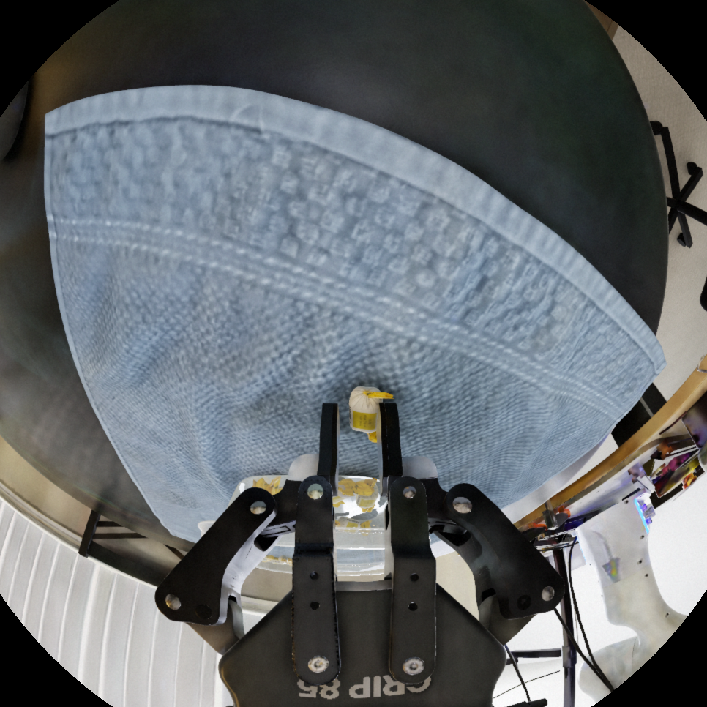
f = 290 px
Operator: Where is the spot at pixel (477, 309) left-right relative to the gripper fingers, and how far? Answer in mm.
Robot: 47 right
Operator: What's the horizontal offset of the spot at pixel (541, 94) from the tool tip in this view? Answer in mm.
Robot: 62 right
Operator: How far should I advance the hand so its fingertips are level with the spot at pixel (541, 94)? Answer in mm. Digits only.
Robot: 16
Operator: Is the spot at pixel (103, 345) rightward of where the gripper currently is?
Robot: No
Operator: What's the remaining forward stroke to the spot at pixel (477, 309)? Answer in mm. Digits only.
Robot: 11
